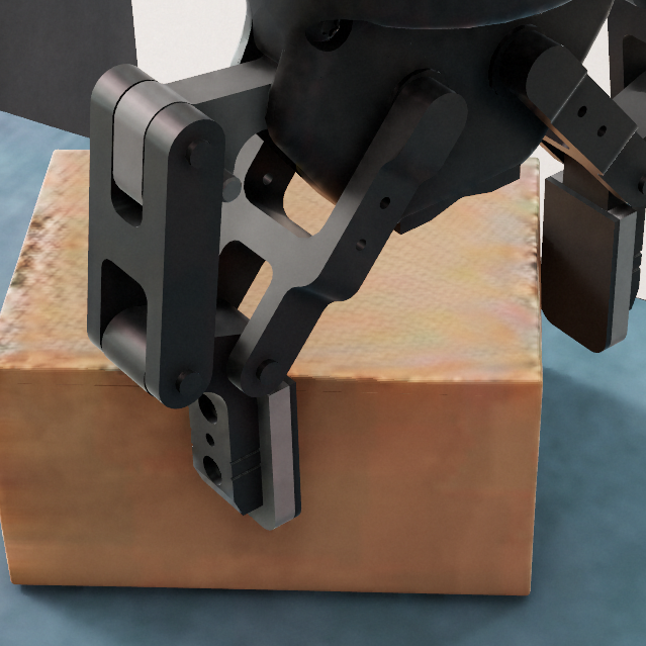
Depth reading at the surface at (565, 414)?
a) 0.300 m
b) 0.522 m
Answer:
b
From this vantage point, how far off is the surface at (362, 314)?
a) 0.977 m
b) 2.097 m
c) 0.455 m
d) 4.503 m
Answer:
c
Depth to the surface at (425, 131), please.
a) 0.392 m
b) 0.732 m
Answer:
a
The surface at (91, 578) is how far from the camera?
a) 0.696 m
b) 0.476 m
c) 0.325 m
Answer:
b
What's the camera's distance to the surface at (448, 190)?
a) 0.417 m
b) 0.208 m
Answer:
a
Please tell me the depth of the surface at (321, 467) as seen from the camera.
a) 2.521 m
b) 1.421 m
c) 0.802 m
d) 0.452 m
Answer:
d
